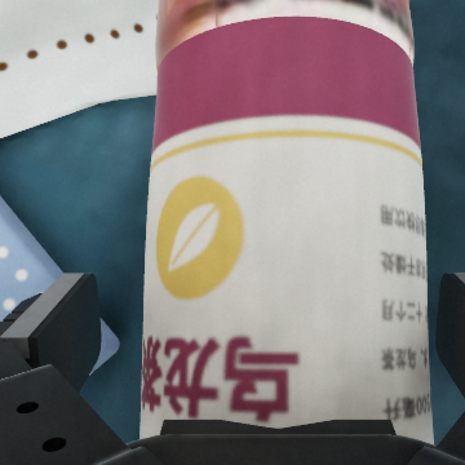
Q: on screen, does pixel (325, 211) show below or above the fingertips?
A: Above.
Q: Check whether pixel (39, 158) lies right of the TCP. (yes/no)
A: No.
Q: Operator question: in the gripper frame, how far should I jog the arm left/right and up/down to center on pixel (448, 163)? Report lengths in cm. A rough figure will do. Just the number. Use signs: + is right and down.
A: (6, -3)
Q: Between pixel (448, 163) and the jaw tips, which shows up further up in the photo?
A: Pixel (448, 163).
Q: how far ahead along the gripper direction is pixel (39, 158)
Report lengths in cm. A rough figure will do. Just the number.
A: 4
